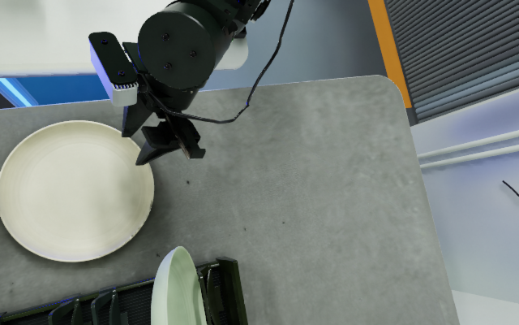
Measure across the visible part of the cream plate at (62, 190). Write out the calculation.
Physical span ≈ 19.9 cm
Edges: (77, 120), (77, 261)
Span in the image = 261 − 120 = 141 px
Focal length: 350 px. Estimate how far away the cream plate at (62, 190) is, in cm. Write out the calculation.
Depth = focal length × physical span / span in the image = 350 × 19.9 / 141 = 49.4 cm
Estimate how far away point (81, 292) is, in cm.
49.4
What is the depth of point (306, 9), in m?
1.630
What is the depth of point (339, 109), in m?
0.693
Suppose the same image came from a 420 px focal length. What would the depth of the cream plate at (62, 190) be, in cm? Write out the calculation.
Depth = focal length × physical span / span in the image = 420 × 19.9 / 141 = 59.3 cm
